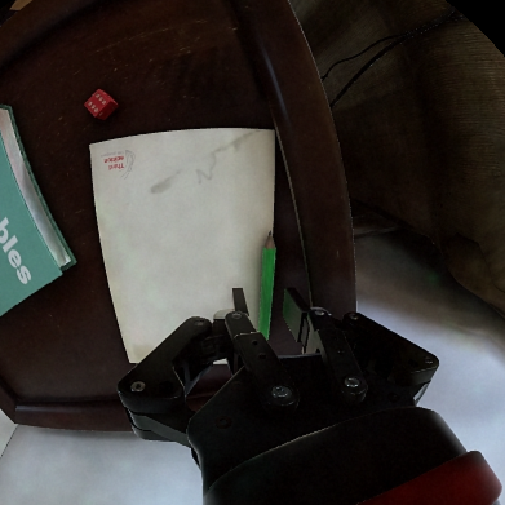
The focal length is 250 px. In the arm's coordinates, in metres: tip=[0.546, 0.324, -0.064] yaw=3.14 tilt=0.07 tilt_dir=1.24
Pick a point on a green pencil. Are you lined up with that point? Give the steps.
Green pencil: at (269, 267)
Spot straight below the gripper: (260, 293)
Gap right in the picture ≈ 0.004 m
Gap up in the picture ≈ 0.021 m
Picture right, in the arm's axes = (cos(yaw), sin(yaw)) = (cos(3.14), sin(3.14)) = (-1.000, 0.002)
Picture up, in the arm's axes = (-sin(yaw), cos(yaw)) = (-0.002, -1.000)
Move = gap right × picture right + gap up × picture up = 0.004 × (-1.000, 0.002) + 0.021 × (-0.002, -1.000) = (-0.004, -0.021) m
Target = tip + move = (0.546, 0.324) + (-0.004, -0.021) = (0.542, 0.303) m
Distance to move = √((-0.004)² + (-0.021)²) = 0.021 m
Lined up (within 0.02 m)? 0.021 ≥ 0.02, so no
